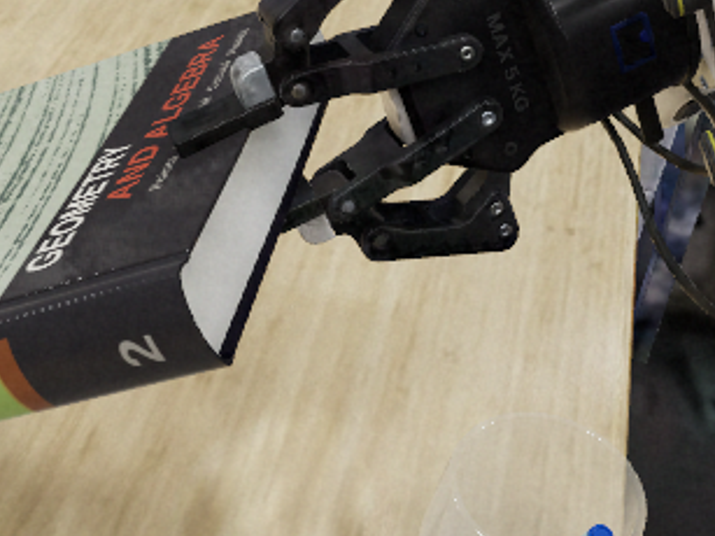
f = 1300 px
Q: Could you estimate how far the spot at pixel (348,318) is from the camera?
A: 759 millimetres
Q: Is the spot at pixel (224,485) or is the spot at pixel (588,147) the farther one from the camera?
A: the spot at pixel (588,147)
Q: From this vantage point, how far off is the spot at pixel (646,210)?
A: 558 millimetres
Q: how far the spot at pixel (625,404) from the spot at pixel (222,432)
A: 229 millimetres
